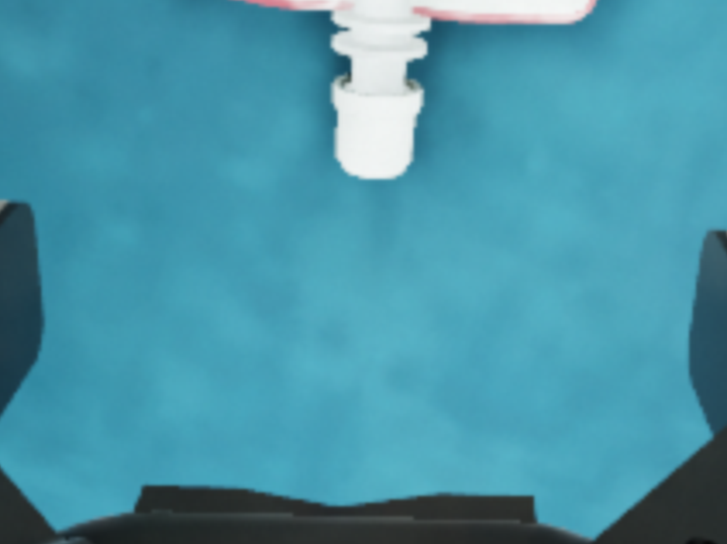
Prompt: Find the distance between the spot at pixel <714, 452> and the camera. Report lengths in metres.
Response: 0.087 m

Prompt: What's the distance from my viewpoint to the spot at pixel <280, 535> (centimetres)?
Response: 8.7 cm

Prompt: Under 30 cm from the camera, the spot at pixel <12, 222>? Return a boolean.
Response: true

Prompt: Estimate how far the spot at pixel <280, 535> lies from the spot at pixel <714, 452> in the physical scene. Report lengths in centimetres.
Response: 3.3 cm

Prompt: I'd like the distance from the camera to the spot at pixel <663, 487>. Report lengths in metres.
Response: 0.083 m

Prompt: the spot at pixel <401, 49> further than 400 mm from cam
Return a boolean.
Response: false

